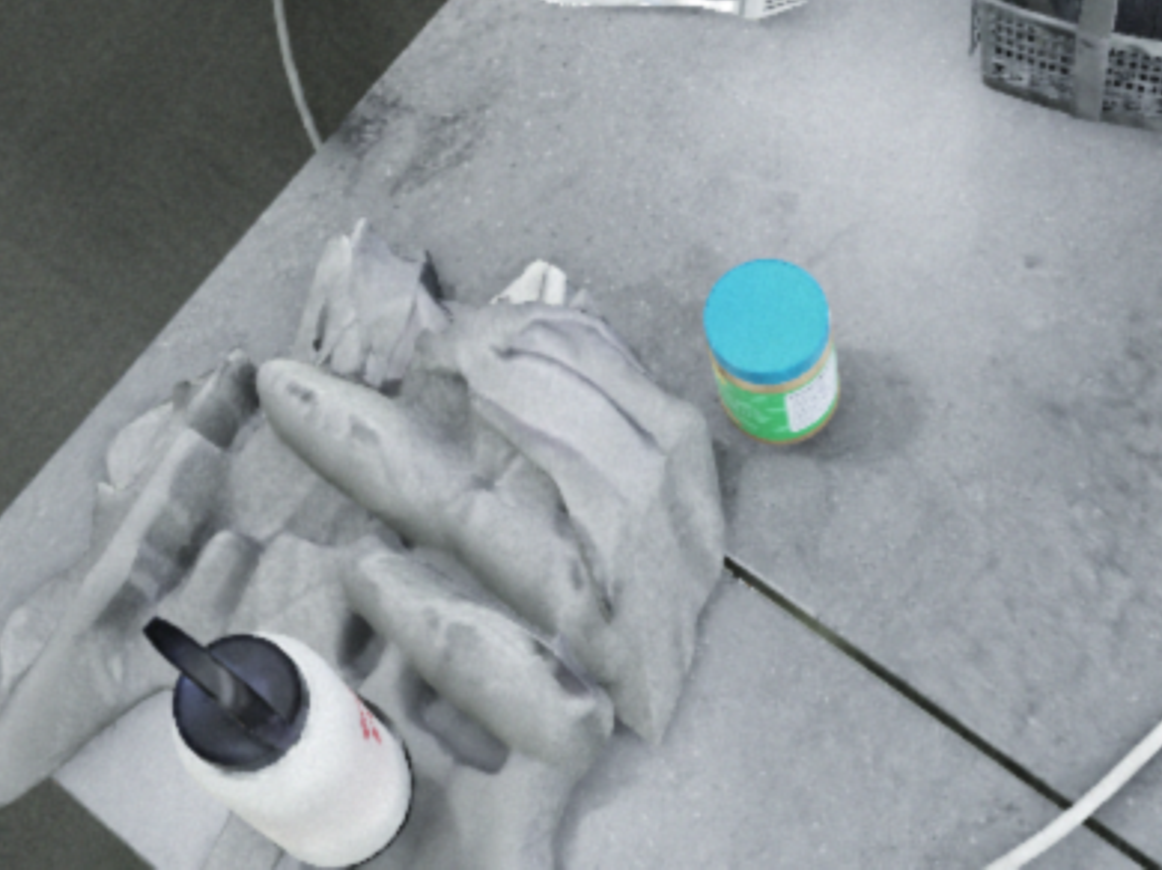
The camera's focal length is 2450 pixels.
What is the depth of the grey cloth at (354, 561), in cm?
152.1
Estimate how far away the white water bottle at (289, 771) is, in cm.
128.5
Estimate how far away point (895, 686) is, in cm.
146.9
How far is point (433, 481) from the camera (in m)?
1.447
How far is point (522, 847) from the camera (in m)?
1.400
